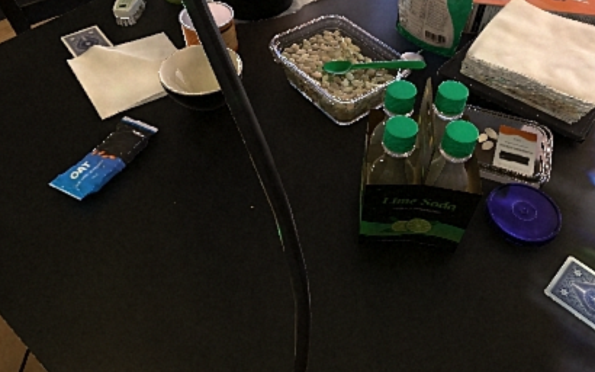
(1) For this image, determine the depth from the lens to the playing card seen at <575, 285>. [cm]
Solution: 45.5
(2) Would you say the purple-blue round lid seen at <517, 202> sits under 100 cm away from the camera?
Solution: Yes
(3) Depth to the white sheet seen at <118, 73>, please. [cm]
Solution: 70.2
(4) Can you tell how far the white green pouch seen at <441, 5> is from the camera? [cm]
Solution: 64.0
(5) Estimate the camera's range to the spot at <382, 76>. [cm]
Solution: 62.7
